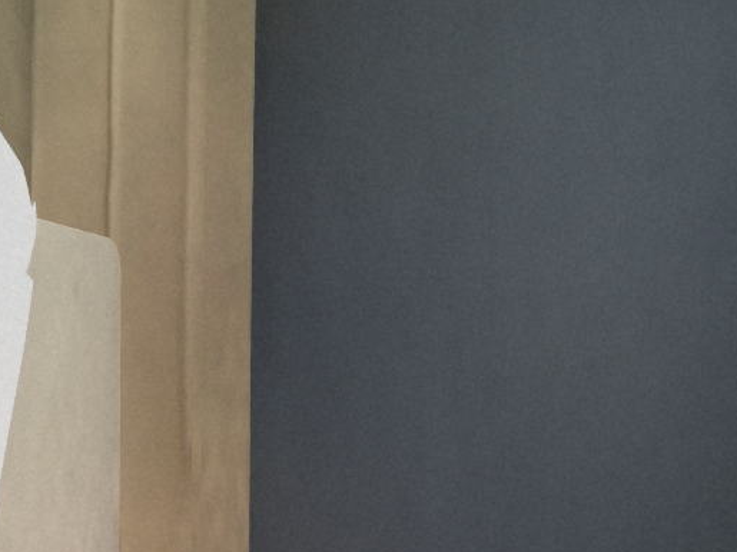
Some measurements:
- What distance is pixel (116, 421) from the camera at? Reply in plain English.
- Pixel (116, 421) sits 113 cm from the camera.
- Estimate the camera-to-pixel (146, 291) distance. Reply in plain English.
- Pixel (146, 291) lies at roughly 198 cm from the camera.
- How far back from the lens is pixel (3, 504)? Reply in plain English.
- Pixel (3, 504) lies at roughly 74 cm from the camera.
